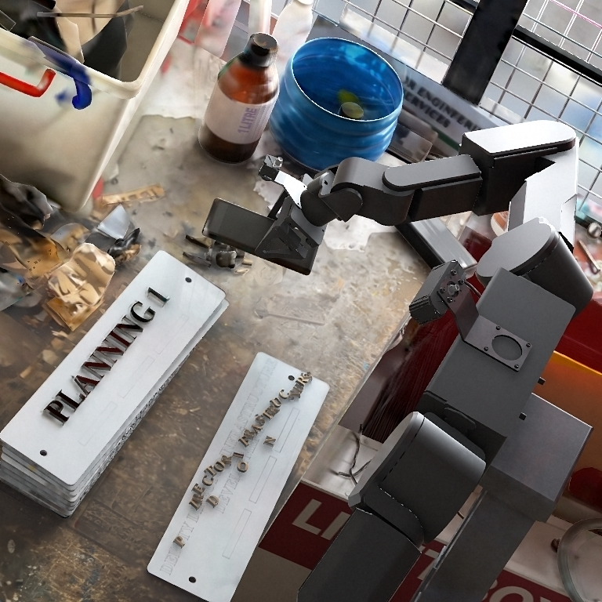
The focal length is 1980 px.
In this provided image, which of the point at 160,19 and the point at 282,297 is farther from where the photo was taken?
the point at 160,19

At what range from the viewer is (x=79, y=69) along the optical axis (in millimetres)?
2707

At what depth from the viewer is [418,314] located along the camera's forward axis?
2382mm

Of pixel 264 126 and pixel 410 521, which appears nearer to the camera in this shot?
pixel 410 521

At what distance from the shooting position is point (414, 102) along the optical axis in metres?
3.334

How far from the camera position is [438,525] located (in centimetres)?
227.3

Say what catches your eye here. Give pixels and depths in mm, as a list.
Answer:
- white sign plate (207, 559): 2624 mm
- brown bottle (240, 89): 3019 mm

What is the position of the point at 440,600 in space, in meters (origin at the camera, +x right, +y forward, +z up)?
(0.187, 2.650, -0.401)

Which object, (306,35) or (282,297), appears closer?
(282,297)

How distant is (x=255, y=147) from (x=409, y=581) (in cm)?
78.9

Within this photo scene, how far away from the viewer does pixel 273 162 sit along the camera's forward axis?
9.208 feet

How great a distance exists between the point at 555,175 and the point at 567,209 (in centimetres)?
9.1

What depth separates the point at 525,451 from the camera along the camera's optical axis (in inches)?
97.58

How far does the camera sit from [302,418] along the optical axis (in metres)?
2.832

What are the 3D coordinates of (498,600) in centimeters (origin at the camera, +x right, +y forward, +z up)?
(33.1, 331.7, -50.2)

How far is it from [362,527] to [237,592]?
125.5 centimetres

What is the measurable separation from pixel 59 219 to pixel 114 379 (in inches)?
14.28

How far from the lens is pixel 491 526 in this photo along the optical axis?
2.521 metres
